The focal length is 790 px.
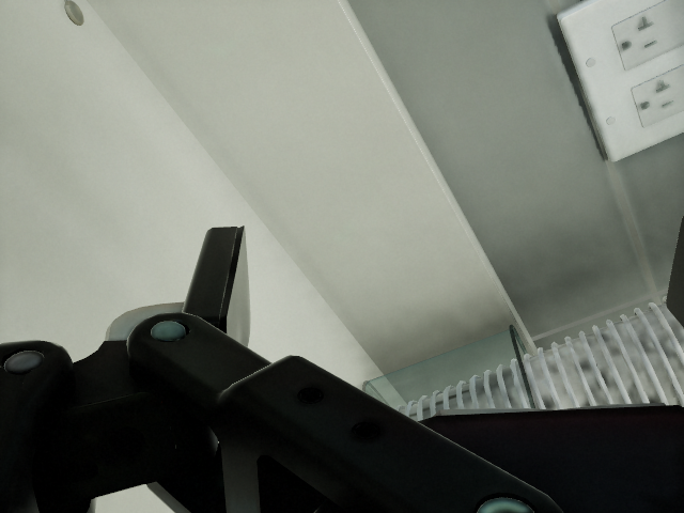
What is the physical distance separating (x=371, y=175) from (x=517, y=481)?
0.40 m

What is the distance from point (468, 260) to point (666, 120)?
149 millimetres

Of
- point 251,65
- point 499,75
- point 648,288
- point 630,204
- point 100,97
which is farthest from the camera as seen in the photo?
point 648,288

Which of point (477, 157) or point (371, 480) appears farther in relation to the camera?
point (477, 157)

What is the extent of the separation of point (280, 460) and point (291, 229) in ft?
1.35

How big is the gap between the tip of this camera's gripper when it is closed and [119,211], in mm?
206

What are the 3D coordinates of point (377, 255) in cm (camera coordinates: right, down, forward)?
(2.3, 0.0, 51.8)

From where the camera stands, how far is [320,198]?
482 millimetres

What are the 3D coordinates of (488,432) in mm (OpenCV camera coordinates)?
(17, 21, 94)

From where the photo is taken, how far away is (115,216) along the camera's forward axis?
33.4 cm

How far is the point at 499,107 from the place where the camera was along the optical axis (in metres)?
0.47

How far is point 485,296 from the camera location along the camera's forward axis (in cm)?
55.2

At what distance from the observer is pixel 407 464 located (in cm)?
7.9

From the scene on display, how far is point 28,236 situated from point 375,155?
0.23 metres

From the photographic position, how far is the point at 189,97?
42.8 centimetres

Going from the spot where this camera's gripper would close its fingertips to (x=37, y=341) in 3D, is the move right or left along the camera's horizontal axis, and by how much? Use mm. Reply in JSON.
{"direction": "left", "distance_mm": 66}

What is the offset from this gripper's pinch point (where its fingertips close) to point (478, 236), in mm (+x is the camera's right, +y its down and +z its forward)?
(70, -9, 373)

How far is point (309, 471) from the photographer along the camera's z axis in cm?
8.3

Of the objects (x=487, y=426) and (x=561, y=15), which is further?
(x=561, y=15)

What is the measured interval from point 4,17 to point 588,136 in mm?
338

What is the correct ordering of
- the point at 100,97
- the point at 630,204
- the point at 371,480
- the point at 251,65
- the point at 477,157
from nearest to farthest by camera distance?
the point at 371,480
the point at 100,97
the point at 251,65
the point at 477,157
the point at 630,204

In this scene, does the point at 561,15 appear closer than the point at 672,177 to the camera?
Yes

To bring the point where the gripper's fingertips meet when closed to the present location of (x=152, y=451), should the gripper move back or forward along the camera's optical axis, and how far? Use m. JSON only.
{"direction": "back", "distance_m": 0.060}

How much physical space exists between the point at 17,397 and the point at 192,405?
0.070 feet

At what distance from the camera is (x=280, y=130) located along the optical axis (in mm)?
447

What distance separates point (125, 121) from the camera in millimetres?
375

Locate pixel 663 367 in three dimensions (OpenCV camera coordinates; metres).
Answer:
(0.187, 0.064, 0.459)
